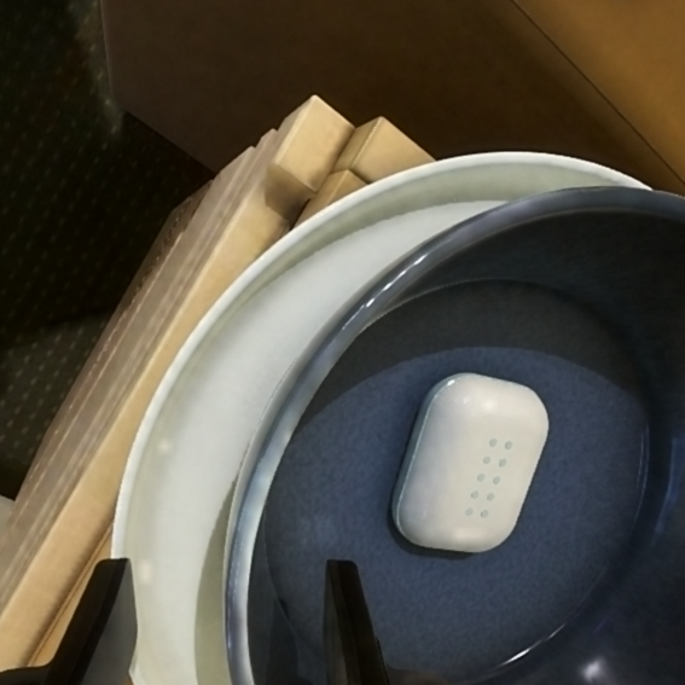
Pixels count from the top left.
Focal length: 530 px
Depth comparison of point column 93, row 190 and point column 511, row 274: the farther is point column 93, row 190.
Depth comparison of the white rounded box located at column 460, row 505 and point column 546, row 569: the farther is point column 546, row 569.
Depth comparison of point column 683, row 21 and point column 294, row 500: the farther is point column 683, row 21.
